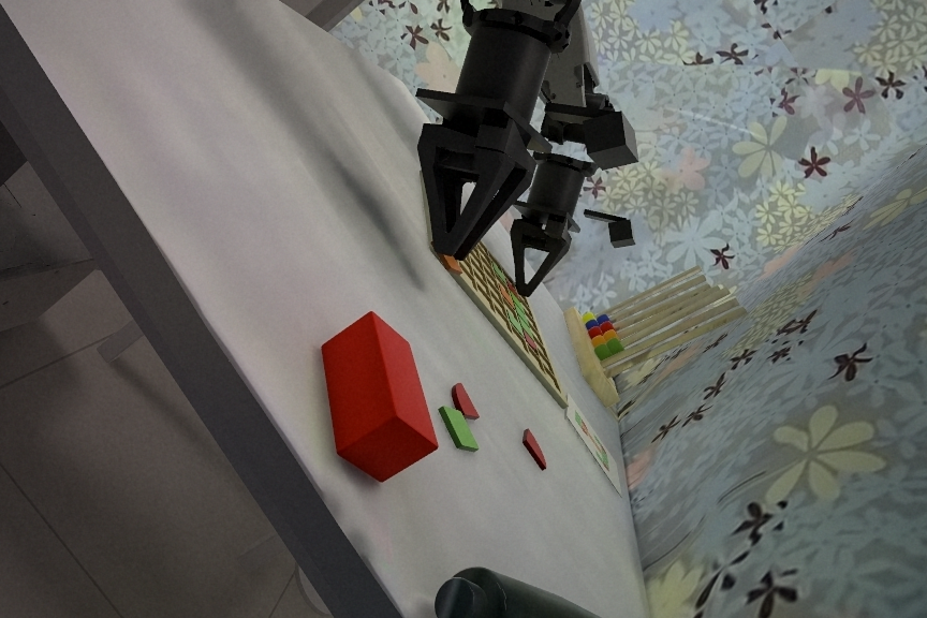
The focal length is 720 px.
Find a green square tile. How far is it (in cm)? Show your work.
Location: (459, 438)
Edges: (447, 406), (469, 451)
Span in pixels = sqrt((469 - 447)**2 + (451 - 406)**2) = 50 px
Actual span ~ 2.7 cm
Depth = focal length * actual span / span in pixels = 720 * 2.7 / 50 = 38.9 cm
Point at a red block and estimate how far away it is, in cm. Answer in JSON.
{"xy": [385, 397], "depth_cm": 27.2}
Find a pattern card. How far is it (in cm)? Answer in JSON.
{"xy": [582, 423], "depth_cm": 73.0}
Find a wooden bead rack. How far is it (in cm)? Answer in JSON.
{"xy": [578, 332], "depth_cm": 107.5}
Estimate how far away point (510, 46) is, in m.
0.48
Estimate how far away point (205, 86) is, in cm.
39.2
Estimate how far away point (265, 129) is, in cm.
43.6
